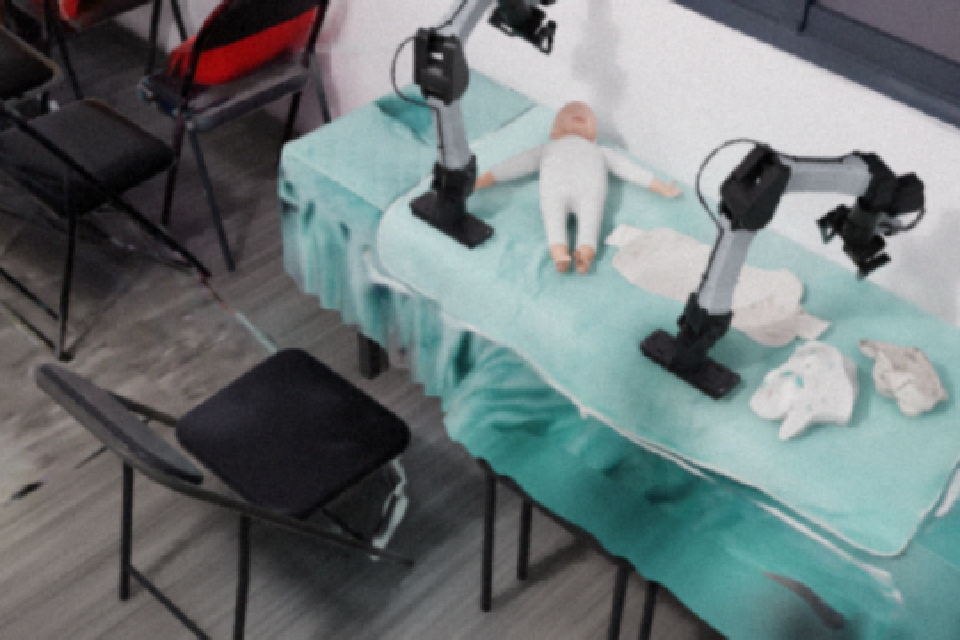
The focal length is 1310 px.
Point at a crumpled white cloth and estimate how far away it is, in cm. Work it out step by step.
Pixel: (923, 381)
Edge pixels: (874, 384), (927, 358)
Size in the image = sqrt((927 - 874)**2 + (384 - 358)**2) = 59 px
Physical size ~ 11.6 cm
Distance from the camera = focal length * physical size / size in the image = 1310 * 11.6 / 59 = 257.6 cm
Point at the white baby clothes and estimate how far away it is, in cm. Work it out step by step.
Pixel: (815, 392)
Edge pixels: (782, 365), (843, 426)
Size in the image = sqrt((843 - 782)**2 + (426 - 365)**2) = 86 px
Physical size ~ 15.9 cm
Distance from the camera = focal length * physical size / size in the image = 1310 * 15.9 / 86 = 242.2 cm
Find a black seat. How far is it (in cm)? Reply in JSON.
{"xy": [326, 427], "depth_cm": 270.6}
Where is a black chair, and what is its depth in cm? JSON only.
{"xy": [95, 152], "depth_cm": 338.3}
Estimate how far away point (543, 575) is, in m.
2.97
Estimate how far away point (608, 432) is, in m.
2.54
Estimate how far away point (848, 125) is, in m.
2.68
